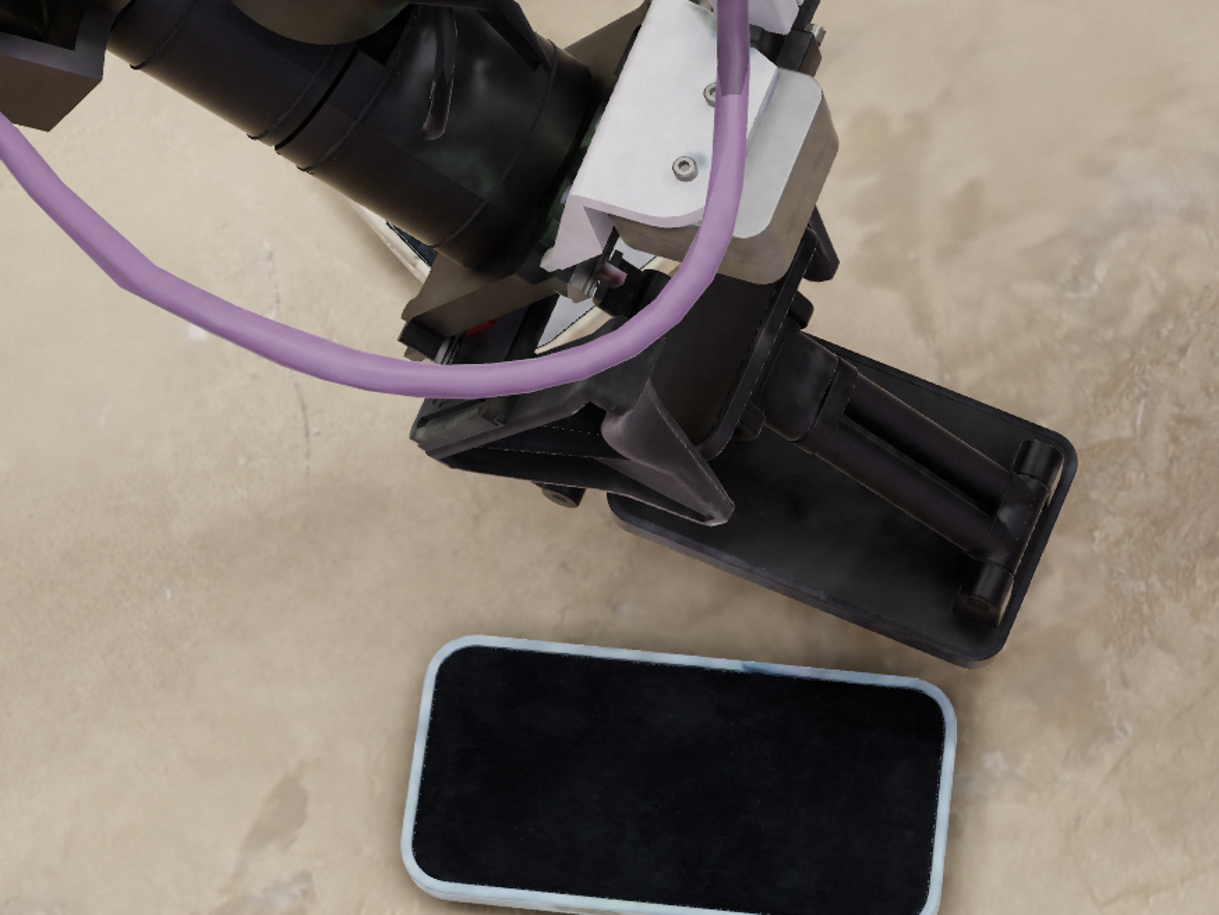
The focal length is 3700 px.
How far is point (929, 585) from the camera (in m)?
0.994
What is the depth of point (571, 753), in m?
1.037
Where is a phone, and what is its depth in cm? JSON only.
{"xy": [597, 832], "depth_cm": 103.0}
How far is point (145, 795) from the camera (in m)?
1.051
